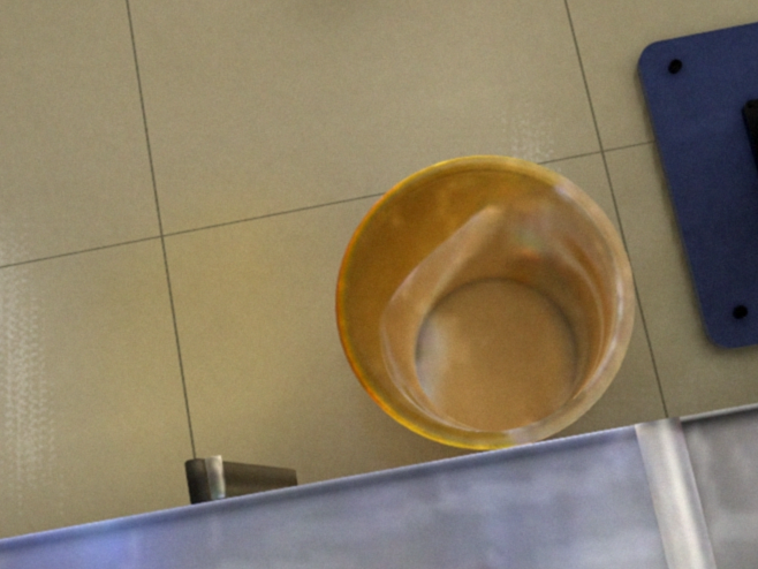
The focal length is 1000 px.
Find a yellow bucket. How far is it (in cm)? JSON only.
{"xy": [512, 317], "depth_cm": 128.0}
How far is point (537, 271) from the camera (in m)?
1.227
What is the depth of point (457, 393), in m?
1.267
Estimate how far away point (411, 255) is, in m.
1.107
